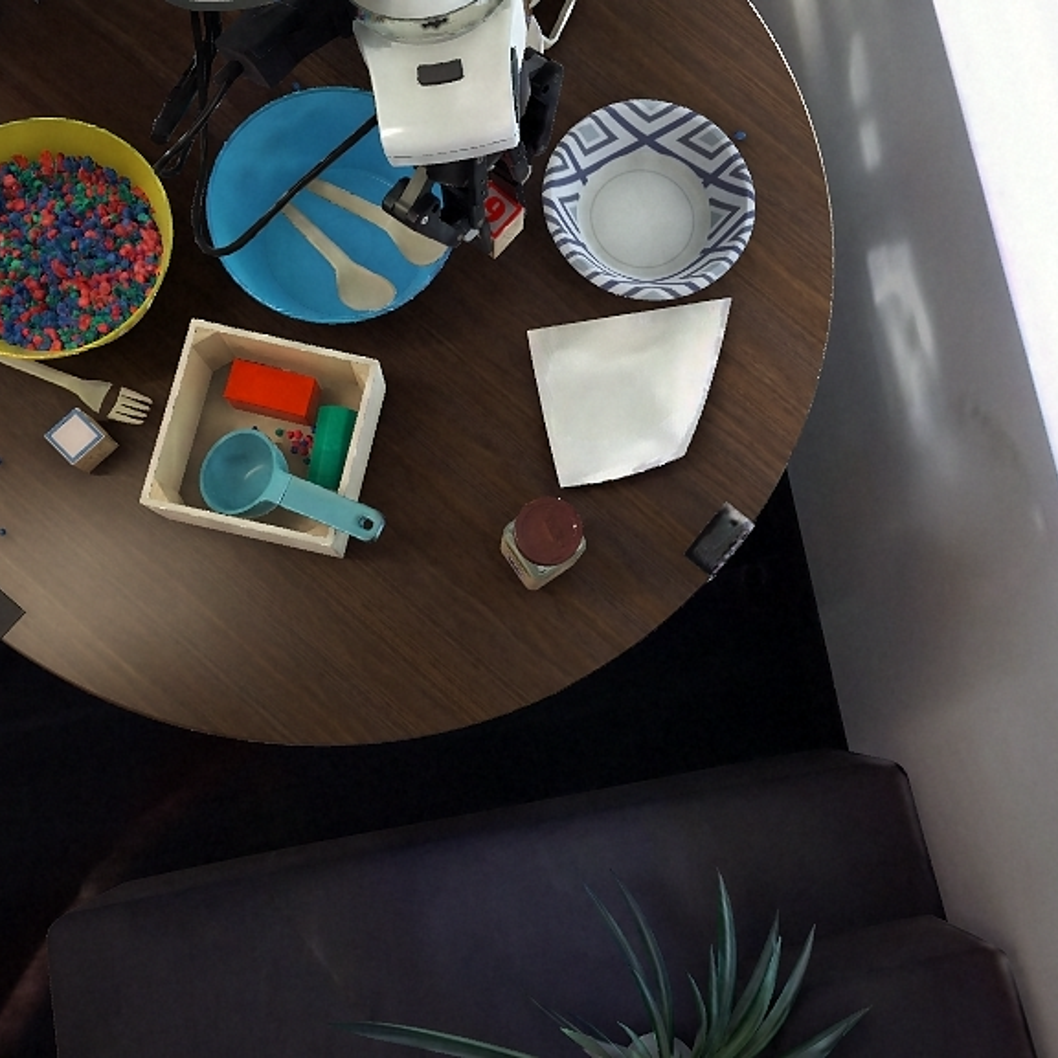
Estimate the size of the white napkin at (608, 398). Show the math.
Actual size ≈ 12.7 cm
Edges: (541, 410), (710, 381)
Apparent size = sqrt((710 - 541)^2 + (410 - 381)^2) = 171 px
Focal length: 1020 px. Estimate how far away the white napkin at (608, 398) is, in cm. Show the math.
Distance = focal length * actual size / apparent size = 1020 * 12.7 / 171 = 75.8 cm
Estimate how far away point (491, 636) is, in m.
0.73
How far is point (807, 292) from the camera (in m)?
0.79
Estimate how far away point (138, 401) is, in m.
0.75
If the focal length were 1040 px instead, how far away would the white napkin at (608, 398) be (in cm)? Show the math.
Distance = focal length * actual size / apparent size = 1040 * 12.7 / 171 = 77.2 cm
